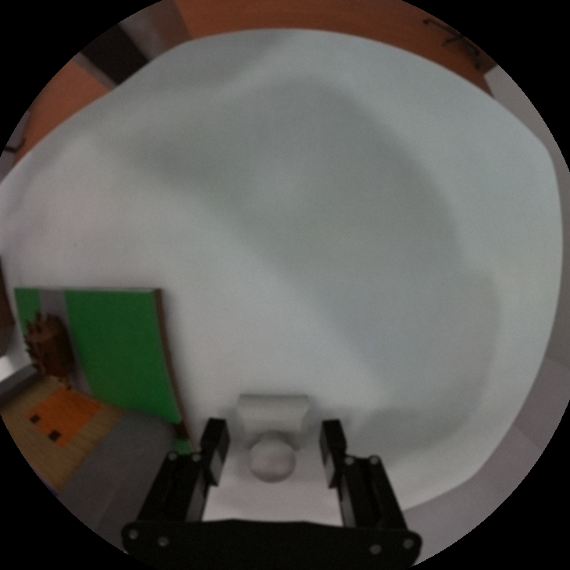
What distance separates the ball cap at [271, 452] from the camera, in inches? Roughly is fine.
3 inches
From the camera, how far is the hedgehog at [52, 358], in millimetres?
66 millimetres
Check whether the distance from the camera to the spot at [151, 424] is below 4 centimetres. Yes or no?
No
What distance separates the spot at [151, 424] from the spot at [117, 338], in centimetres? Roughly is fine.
5 centimetres
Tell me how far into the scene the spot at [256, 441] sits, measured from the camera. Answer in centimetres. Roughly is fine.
9 centimetres
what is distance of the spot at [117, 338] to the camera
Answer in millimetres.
82 millimetres
